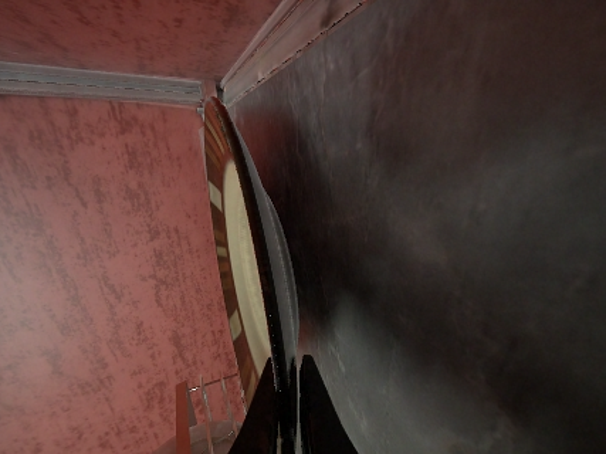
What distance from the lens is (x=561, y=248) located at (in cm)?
4.6

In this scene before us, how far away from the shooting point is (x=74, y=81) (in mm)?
284

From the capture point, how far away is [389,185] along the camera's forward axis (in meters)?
0.075

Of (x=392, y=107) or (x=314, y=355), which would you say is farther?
(x=314, y=355)

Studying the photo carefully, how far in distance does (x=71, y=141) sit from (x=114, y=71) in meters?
0.128

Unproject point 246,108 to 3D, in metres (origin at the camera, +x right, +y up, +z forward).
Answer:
(-0.047, 0.094, 0.169)

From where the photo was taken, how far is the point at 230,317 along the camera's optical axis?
0.763ft

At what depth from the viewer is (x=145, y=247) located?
40.7 cm

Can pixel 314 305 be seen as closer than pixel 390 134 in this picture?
No

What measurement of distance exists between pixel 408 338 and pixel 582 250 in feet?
0.177

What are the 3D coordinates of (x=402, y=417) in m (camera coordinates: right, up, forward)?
(0.040, -0.078, 0.092)

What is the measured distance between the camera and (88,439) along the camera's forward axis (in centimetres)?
43.9

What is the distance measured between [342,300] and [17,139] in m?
0.498

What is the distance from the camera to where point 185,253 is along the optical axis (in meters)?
0.452

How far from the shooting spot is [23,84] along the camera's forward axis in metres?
0.260

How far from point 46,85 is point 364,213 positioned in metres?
0.459
